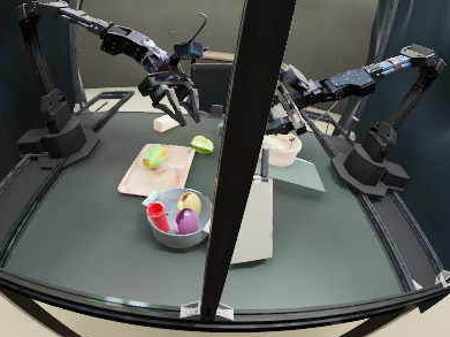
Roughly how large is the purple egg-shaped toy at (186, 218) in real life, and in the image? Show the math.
True size ≈ 4.2 cm
Endpoints: (186, 208), (186, 234)
Size in the image = 234 - 208 = 26 px
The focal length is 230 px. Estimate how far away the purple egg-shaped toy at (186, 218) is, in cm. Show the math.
Distance from the camera = focal length * true size / size in the image = 230 * 4.2 / 26 = 37.2 cm
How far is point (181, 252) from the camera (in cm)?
39.3
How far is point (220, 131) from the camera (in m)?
0.729
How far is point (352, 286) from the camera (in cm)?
38.2
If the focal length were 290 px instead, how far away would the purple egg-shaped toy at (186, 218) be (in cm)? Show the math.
Distance from the camera = focal length * true size / size in the image = 290 * 4.2 / 26 = 46.8 cm
